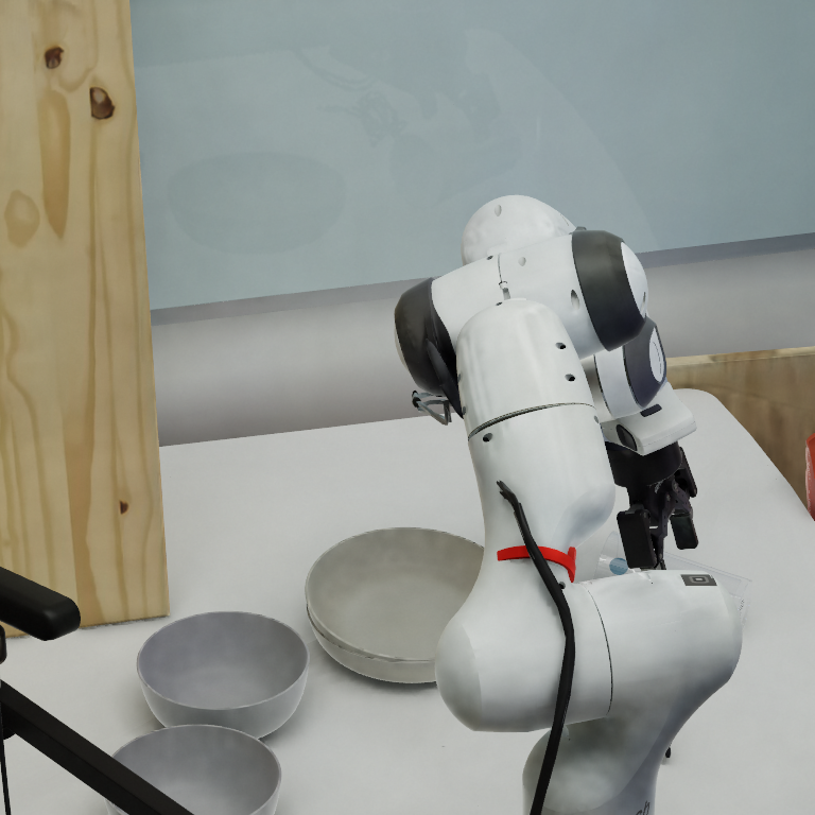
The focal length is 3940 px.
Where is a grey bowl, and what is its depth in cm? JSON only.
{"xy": [204, 669], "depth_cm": 391.6}
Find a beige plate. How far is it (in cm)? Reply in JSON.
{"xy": [393, 673], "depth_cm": 387.4}
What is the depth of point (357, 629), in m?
3.959
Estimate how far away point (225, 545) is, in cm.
413.6
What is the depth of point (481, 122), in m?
4.213
